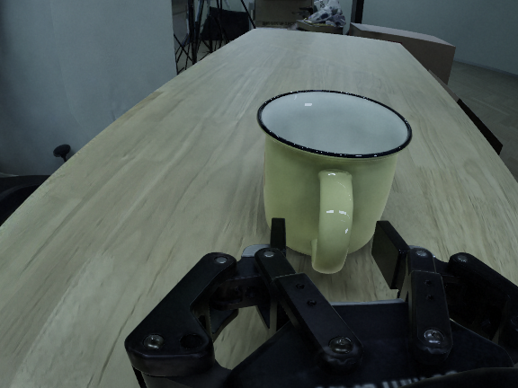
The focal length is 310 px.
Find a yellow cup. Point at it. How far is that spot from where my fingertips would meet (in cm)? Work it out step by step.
Where the fingertips would meet: pixel (329, 233), depth: about 17.1 cm
Yellow cup: pixel (344, 140), depth: about 23.8 cm
Forward = object depth - fingertip depth = 23.8 - 17.1 = 6.7 cm
Right of the fingertips: about 2.3 cm
Down from the fingertips: about -6.1 cm
Total distance = sqrt(forward^2 + right^2 + down^2) = sqrt(6.7^2 + 2.3^2 + (-6.1)^2) = 9.3 cm
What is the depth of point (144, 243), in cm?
21.1
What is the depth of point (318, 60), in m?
0.642
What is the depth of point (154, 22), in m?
1.527
